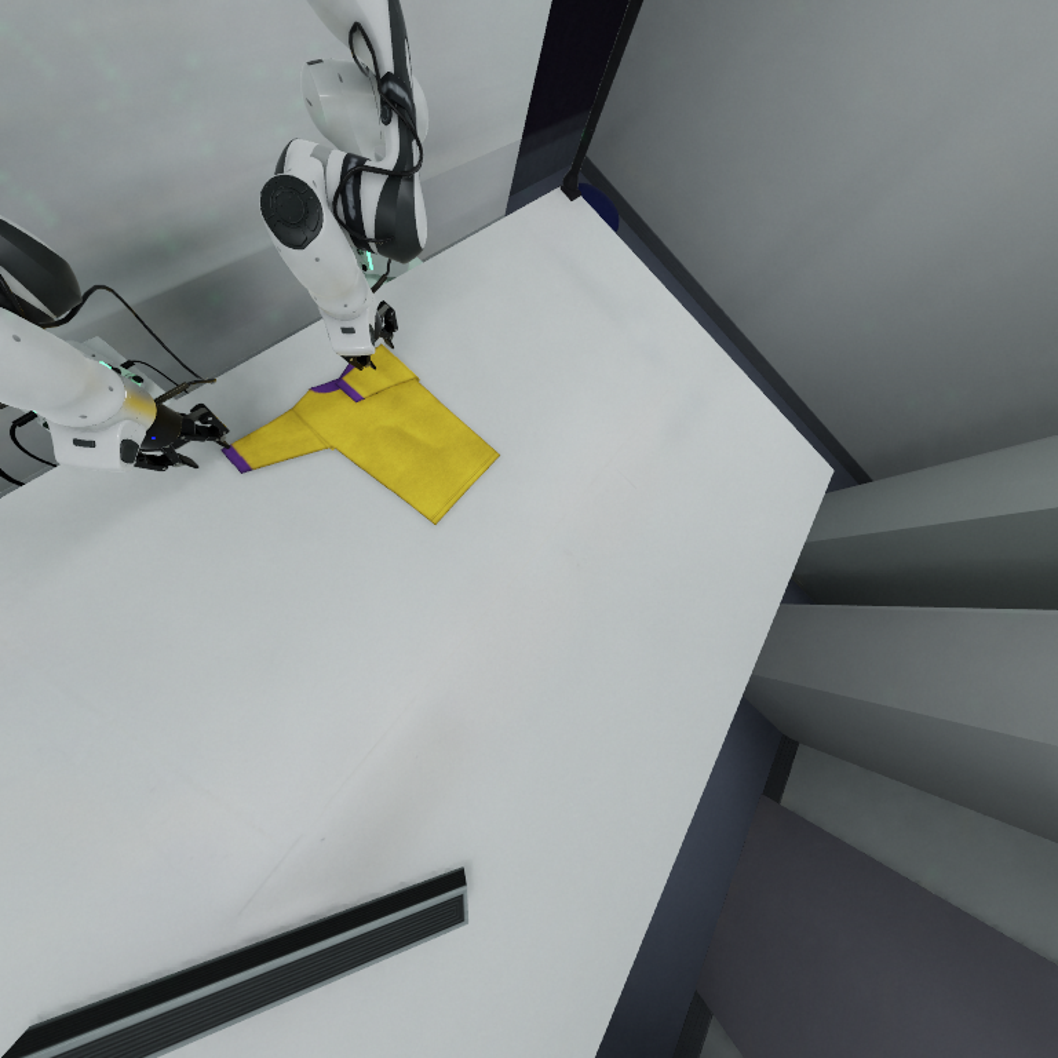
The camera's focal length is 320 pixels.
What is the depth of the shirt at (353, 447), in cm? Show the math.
Real span ~ 42.0 cm
Edges: (301, 398), (435, 524)
Apparent span = sqrt((435 - 301)**2 + (524 - 398)**2) = 184 px
Distance from the camera = focal length * real span / apparent span = 320 * 42.0 / 184 = 73.0 cm
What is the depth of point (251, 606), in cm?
63.3
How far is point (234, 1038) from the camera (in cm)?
51.6
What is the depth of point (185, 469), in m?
0.642
